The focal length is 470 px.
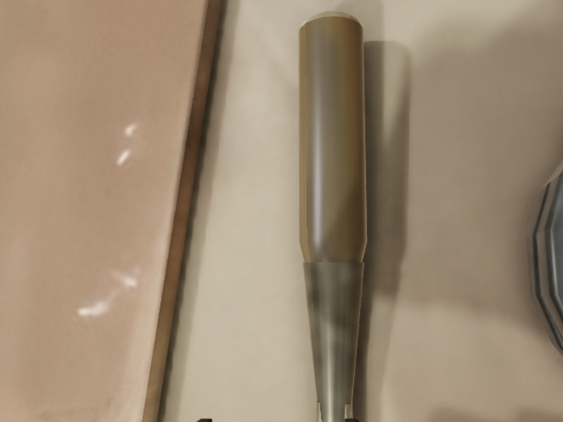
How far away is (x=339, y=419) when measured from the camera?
0.484 ft

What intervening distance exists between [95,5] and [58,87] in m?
0.039

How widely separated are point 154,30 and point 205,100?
0.036 m

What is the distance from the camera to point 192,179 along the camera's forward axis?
19.0cm

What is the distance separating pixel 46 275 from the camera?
0.189 m

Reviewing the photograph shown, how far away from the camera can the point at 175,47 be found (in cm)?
19.1

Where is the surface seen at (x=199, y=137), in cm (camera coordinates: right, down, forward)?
(-3.3, -3.0, 19.3)

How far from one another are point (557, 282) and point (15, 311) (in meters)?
0.194

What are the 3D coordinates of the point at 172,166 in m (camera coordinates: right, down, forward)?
(-0.042, -0.017, 0.182)

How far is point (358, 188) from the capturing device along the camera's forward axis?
153mm

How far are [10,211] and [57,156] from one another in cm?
3.1

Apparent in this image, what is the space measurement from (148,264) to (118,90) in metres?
0.074

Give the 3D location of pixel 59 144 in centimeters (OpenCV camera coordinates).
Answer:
(-9.3, -2.8, 19.9)

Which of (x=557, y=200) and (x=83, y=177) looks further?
(x=83, y=177)

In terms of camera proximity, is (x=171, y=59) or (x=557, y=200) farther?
(x=171, y=59)

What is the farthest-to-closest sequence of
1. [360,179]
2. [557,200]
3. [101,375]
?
[101,375]
[360,179]
[557,200]

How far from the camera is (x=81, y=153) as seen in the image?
0.195 meters

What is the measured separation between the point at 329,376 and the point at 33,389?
11.7cm

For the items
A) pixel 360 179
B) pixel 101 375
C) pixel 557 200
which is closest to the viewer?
pixel 557 200

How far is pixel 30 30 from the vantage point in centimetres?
21.4

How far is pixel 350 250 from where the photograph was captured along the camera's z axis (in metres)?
0.149

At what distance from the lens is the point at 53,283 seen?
0.188 m

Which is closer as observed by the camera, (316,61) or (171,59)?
(316,61)
